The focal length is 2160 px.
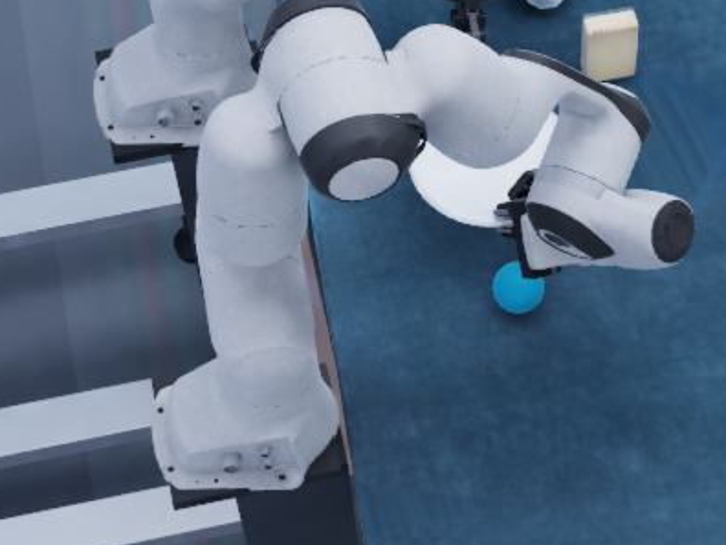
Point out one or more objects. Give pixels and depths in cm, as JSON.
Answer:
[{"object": "bright blue ball", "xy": [521, 296], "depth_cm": 262.5}, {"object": "sponge", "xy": [609, 50], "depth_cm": 278.6}]

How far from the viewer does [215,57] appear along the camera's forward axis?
106.83 inches

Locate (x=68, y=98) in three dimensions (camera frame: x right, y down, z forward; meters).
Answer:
(-0.509, -0.301, 3.764)

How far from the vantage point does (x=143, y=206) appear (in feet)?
11.178

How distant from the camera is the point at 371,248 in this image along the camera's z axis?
8.957 feet

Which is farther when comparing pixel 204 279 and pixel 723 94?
pixel 723 94

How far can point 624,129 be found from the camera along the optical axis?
231.1 cm

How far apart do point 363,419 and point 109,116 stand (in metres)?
0.548

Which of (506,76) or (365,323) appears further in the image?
(365,323)

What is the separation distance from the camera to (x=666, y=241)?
7.576 ft

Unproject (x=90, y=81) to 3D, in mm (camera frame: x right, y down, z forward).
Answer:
(-473, -331, 3779)

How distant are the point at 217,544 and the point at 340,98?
1470mm

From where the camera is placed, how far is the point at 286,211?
211.9 cm

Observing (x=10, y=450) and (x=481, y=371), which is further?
(x=10, y=450)

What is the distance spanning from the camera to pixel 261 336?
2.225 metres

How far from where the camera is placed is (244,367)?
2.232 m

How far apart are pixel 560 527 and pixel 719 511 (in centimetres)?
18.9

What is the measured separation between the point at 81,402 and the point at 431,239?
0.753m
